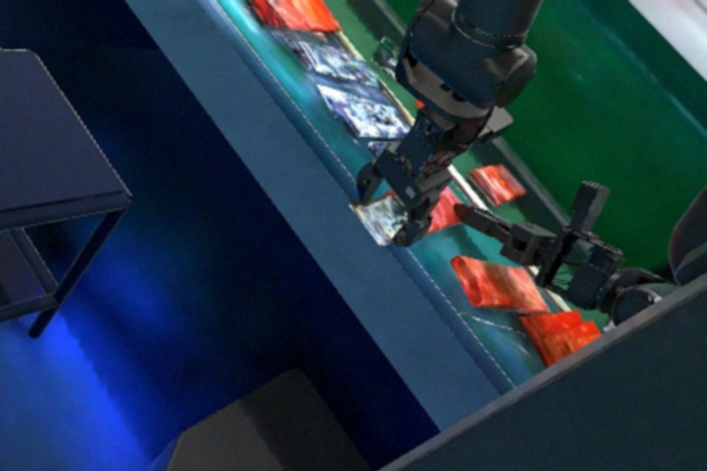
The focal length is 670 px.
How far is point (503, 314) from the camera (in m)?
1.071
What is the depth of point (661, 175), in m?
1.414
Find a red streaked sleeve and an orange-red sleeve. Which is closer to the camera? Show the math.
Red streaked sleeve: pixel (491, 185), depth ≈ 133.5 cm
Orange-red sleeve: pixel (475, 282), depth ≈ 107.5 cm
Comparison: 107.5 < 133.5
Answer: orange-red sleeve
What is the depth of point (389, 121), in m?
1.229
